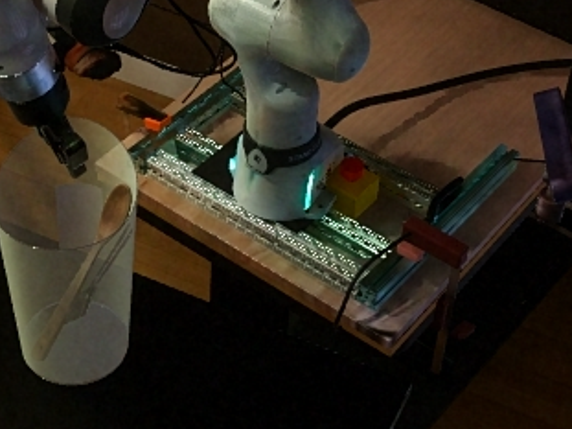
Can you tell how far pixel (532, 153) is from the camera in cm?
242
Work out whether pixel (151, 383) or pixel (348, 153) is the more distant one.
pixel (348, 153)
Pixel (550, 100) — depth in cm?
173
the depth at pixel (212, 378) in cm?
202
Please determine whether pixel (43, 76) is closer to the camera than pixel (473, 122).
yes
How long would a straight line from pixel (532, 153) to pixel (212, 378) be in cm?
74
